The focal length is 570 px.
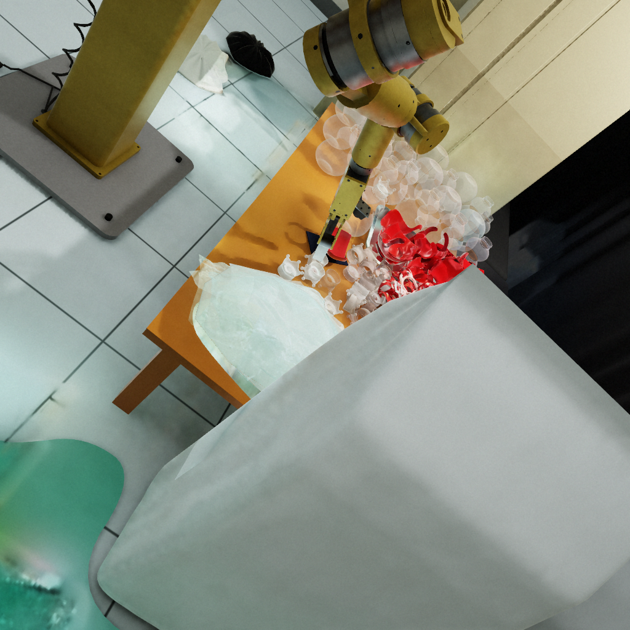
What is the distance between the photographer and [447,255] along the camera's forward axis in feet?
5.240

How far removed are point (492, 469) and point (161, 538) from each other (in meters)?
0.458

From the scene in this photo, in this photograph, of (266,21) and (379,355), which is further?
(266,21)

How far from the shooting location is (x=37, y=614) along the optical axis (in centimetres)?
86.0

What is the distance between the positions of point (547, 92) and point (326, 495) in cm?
149.5

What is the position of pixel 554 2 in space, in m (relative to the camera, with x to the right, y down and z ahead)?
(0.637, -0.831, 1.517)

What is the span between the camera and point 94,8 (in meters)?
1.241

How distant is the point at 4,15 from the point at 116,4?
0.586 meters

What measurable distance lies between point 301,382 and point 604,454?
1.131 ft

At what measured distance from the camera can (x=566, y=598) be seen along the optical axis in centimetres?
60.5

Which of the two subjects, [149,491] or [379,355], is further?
[149,491]

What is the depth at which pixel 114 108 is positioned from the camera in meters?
1.265

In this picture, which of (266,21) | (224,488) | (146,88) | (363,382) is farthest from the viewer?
(266,21)

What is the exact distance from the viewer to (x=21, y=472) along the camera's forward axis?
0.946 m

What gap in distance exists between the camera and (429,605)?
64.5 cm

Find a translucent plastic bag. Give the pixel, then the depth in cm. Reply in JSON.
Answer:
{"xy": [258, 354], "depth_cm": 93.1}

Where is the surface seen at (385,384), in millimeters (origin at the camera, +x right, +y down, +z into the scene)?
(66, 66, 539)

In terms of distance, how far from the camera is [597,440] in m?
0.581
